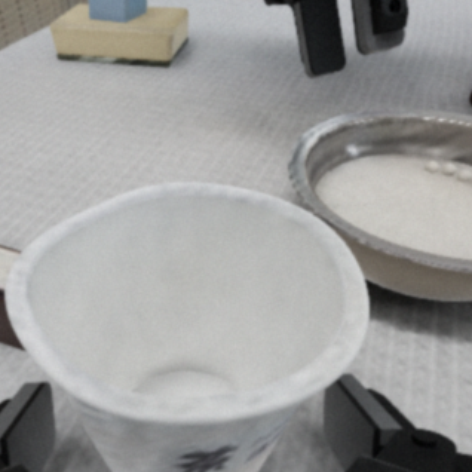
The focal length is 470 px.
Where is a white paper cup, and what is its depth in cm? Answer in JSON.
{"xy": [175, 379], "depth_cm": 17.6}
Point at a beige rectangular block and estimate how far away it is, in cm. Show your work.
Pixel: (158, 40)
Edges: (50, 32), (188, 38)
Size in pixels = √((188 - 50)² + (38 - 32)²) = 138 px
True size ≈ 12.7 cm
Depth = focal length × true size / size in pixels = 470 × 12.7 / 138 = 43.3 cm
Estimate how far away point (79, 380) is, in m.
0.084
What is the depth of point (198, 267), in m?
0.146
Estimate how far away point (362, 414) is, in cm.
11.5
